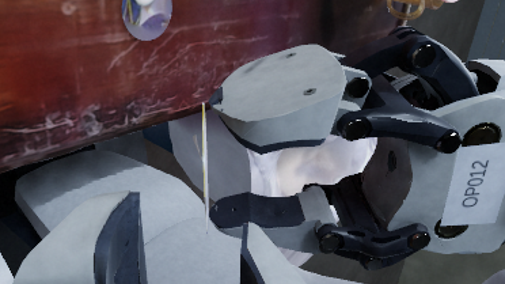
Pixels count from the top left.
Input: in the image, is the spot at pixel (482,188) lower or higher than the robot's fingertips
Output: higher
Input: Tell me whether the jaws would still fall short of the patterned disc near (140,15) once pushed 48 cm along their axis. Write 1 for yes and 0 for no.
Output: 0
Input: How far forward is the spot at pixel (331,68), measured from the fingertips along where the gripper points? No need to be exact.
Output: 3 cm
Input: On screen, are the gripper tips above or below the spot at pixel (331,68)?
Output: below
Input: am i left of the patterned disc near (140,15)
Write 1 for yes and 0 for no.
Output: 0
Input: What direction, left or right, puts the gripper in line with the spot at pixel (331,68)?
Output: right
